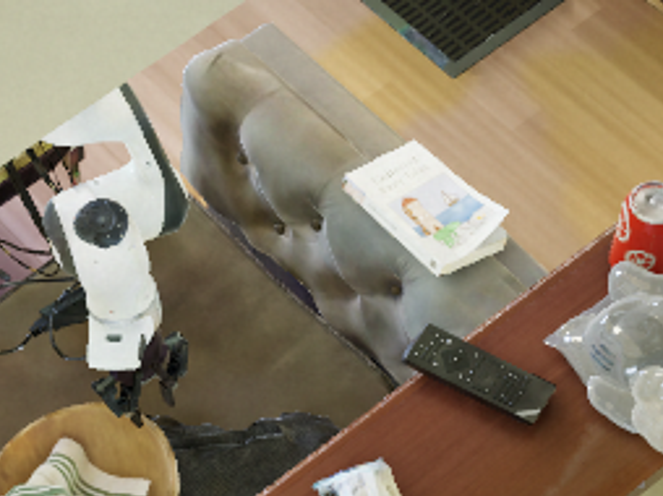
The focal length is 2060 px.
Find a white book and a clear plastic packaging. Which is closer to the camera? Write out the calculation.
White book: pixel (431, 225), depth ≈ 276.2 cm
Clear plastic packaging: pixel (643, 356), depth ≈ 219.7 cm
Compare the depths: 219.7 < 276.2
Closer to the camera: clear plastic packaging
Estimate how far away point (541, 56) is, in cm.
386.0
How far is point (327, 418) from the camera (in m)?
2.941
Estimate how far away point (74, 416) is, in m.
2.810
